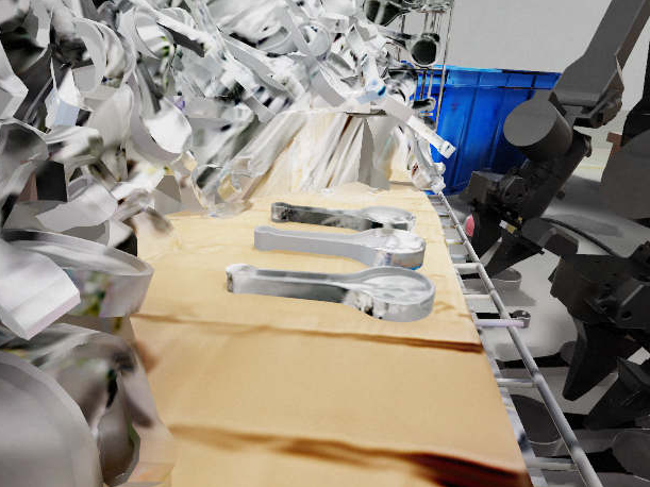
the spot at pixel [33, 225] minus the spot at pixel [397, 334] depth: -2.4 in
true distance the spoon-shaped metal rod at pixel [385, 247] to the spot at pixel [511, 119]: 10.7 in
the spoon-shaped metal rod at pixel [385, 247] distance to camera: 13.4 in
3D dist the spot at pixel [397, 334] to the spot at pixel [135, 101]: 12.0 in
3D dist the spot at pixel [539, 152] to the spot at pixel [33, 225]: 19.4 in
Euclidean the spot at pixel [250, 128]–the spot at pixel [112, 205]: 12.1 in
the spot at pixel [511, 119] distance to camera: 19.4 in
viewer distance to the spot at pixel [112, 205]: 7.9 in
